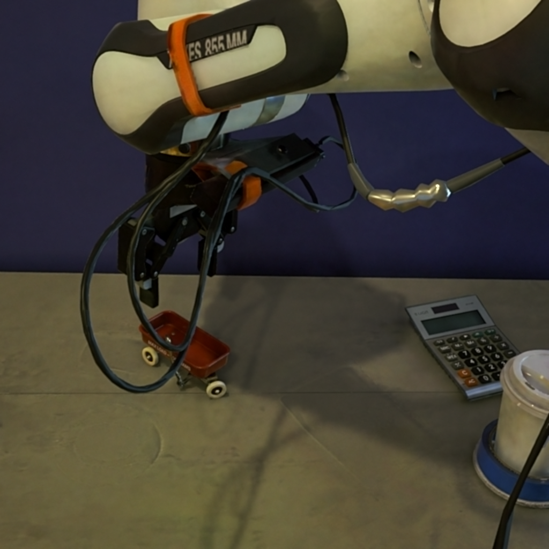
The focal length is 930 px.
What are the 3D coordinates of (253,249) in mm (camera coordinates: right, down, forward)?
(-27, -32, 1183)

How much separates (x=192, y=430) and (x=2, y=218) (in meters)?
0.368

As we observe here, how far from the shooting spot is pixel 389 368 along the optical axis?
1052 millimetres

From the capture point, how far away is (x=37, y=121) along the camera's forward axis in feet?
3.428

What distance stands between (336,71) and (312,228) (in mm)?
620

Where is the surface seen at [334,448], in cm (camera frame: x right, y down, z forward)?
(6.0, 17.5, 93.8)

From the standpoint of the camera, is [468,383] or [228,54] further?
[468,383]

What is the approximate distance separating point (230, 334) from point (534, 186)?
439mm

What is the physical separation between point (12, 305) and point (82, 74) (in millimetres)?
278

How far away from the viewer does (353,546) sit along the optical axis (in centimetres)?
83.8

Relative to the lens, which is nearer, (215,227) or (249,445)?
(215,227)

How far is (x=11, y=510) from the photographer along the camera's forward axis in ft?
2.737

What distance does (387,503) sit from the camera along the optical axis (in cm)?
88.4

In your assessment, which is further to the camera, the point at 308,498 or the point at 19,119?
the point at 19,119

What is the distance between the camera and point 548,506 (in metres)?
0.894

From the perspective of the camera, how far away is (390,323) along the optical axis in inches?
44.17

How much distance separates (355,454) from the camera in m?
0.934

